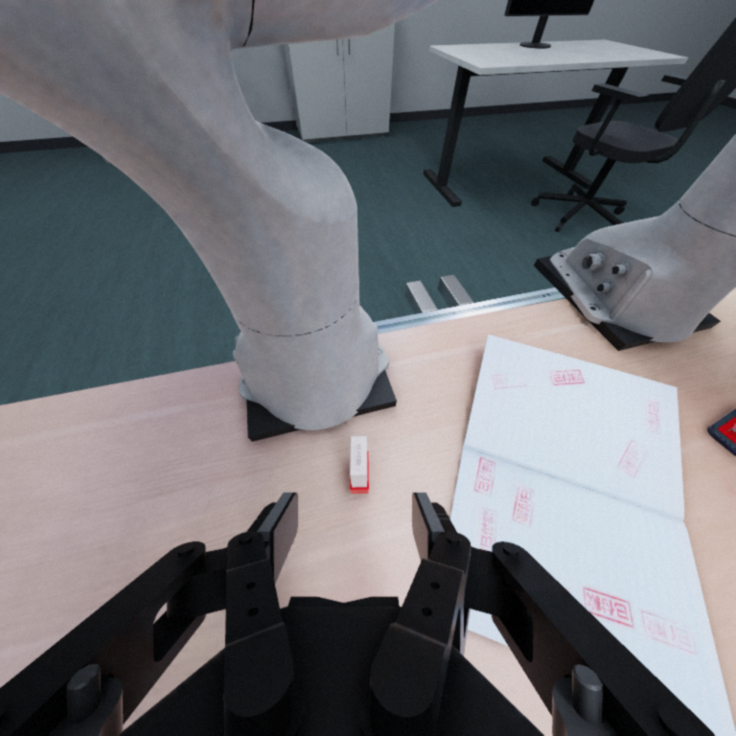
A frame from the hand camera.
What's the distance from my viewpoint to pixel (521,480)? -> 293 millimetres
Less than 700 millimetres between the lens and pixel (287,456)? Answer yes or no. -> yes
Please tell me the depth of the small stamp at (356,471) as seen from the camera. -> 238 millimetres
Compared with pixel (192,172), is pixel (173,458) farther from the camera? Answer yes or no. -> yes
When you look at this photo, can you tell me which of the two, pixel (193,601) or pixel (275,324), is positioned farther away from the camera that took it? -> pixel (275,324)
how far apart pixel (287,456) and the small stamp at (356,471) -> 108 millimetres
What's the depth of pixel (111,44) in this frame? -> 81 millimetres
How far off is pixel (521,480) from pixel (275,324)? -> 285 millimetres
